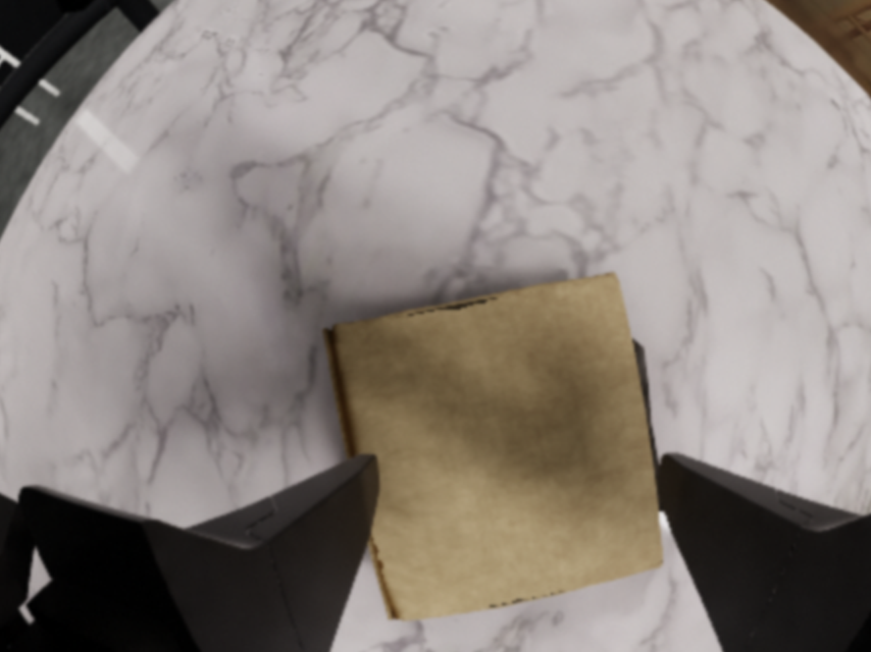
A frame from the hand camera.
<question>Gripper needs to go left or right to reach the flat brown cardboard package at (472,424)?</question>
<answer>left</answer>
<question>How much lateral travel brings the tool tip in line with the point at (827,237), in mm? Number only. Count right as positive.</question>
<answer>182</answer>
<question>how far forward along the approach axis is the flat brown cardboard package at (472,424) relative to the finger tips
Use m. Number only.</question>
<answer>0.038</answer>
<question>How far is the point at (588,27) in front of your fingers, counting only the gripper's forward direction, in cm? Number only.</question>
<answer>12.9</answer>
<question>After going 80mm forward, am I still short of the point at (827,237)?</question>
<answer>yes</answer>
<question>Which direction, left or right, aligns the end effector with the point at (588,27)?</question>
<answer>right</answer>
